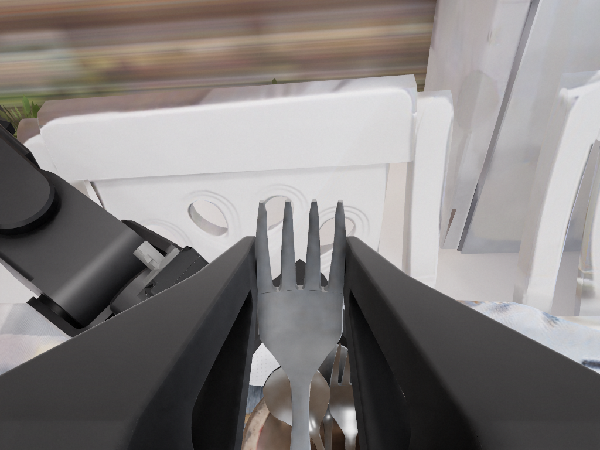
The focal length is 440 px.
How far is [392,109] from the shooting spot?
0.34m

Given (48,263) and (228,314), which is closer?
(228,314)

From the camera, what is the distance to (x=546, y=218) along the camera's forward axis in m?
0.41

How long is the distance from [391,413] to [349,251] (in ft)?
0.12

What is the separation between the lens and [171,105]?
14.06 inches

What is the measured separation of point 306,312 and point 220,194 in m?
0.30

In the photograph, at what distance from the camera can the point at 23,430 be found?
0.121 ft

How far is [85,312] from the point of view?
0.24 m

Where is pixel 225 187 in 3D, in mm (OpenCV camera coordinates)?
(-69, -35, 408)

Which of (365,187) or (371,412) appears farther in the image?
(365,187)

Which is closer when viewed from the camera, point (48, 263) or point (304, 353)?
point (304, 353)

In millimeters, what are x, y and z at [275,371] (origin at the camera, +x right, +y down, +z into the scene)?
(-12, 74, 221)

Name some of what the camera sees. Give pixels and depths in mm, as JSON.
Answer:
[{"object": "white chair", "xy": [541, 269], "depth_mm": 443}, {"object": "silver fork", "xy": [286, 309], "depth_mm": 122}]

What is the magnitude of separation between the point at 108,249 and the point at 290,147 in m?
0.17

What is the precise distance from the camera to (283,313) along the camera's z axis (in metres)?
0.12

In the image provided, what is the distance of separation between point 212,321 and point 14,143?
0.926ft

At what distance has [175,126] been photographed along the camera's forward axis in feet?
1.18

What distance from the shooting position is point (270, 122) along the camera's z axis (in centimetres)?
35.4
